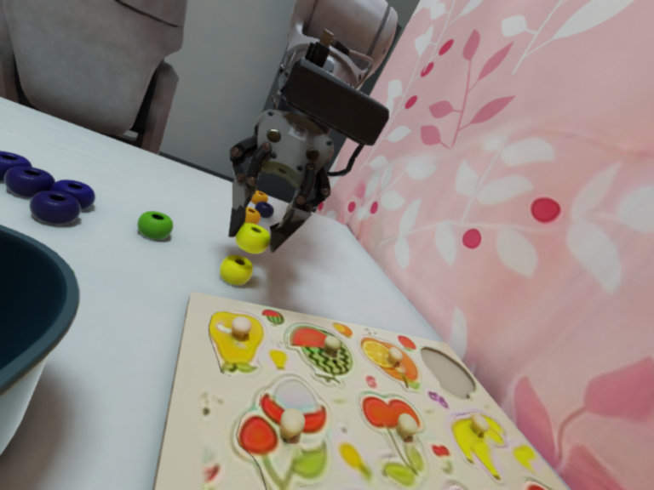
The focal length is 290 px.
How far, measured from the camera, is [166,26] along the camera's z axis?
1.545 feet

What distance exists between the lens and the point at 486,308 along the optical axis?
1.127 ft

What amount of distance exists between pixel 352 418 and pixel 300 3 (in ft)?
1.17

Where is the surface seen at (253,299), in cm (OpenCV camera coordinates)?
(-6.8, 5.0, 27.2)

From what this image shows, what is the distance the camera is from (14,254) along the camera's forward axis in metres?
0.12

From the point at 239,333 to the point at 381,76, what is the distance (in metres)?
0.70

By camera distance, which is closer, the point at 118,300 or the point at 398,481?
the point at 398,481

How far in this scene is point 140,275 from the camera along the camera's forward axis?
23.1 cm

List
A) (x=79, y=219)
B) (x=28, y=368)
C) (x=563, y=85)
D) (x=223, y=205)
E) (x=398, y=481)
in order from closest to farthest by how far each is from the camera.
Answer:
1. (x=28, y=368)
2. (x=398, y=481)
3. (x=79, y=219)
4. (x=563, y=85)
5. (x=223, y=205)

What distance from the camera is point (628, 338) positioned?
0.24 m

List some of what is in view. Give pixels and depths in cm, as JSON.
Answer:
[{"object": "yellow-green bead", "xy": [257, 242], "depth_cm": 26.2}, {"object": "wooden fruit puzzle board", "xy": [205, 422], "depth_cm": 15.0}]

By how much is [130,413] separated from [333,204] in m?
0.62

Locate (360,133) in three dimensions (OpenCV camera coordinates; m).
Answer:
(0.022, -0.073, 0.193)

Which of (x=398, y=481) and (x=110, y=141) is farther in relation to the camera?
(x=110, y=141)

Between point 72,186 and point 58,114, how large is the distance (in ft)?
1.05

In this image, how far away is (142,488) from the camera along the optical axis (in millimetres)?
123

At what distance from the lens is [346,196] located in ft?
2.18

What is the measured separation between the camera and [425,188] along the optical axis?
46.8 centimetres
